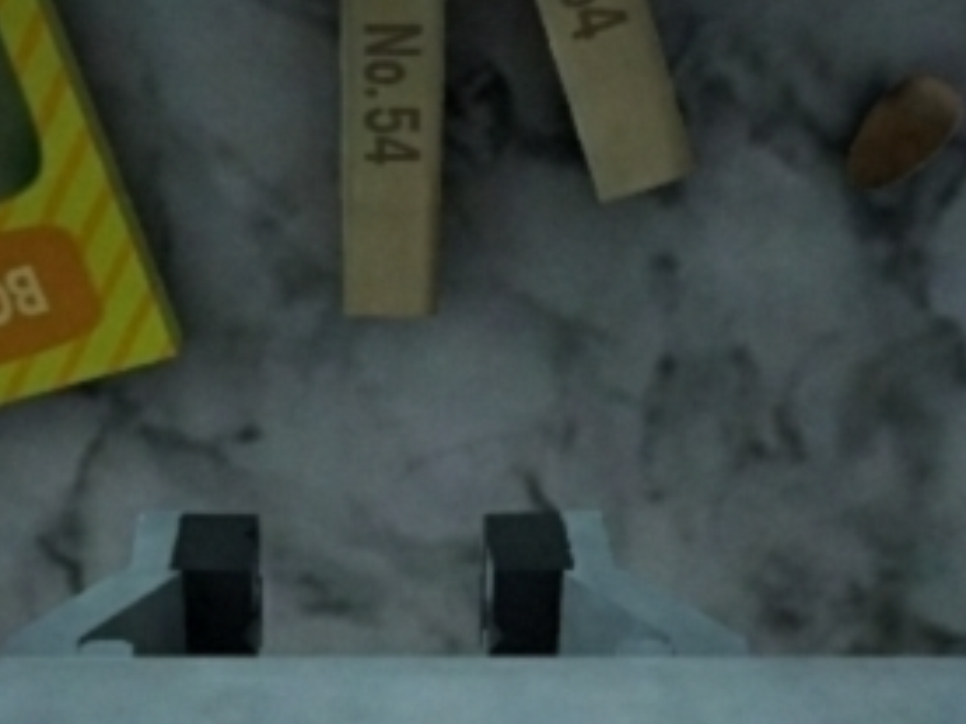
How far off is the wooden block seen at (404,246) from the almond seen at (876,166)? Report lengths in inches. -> 3.2
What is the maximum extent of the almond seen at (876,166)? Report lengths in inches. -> 0.9
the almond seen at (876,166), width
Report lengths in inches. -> 0.5
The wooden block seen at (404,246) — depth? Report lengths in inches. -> 10.9
